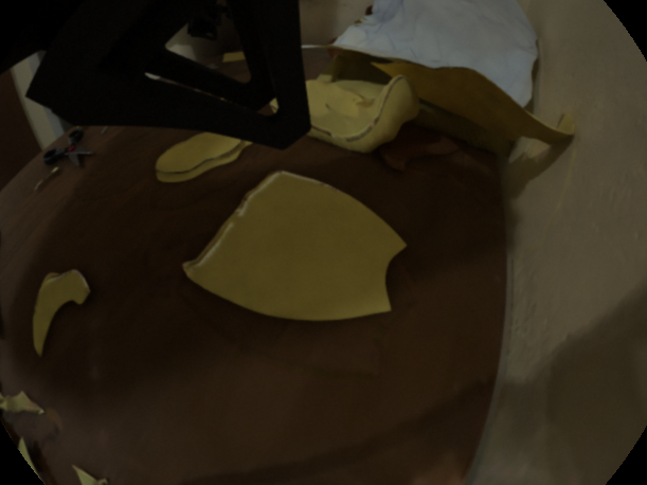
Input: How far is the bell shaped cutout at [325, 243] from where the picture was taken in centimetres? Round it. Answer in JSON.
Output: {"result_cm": 14}
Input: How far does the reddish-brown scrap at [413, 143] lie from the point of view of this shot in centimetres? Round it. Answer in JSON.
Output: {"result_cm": 22}
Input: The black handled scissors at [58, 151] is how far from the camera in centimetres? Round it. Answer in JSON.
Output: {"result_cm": 18}
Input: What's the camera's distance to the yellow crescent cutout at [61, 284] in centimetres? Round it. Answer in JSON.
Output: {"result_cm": 10}
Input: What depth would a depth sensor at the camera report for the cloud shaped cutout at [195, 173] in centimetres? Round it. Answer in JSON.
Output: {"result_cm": 17}
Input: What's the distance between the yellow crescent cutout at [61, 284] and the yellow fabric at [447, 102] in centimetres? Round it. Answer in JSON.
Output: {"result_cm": 34}
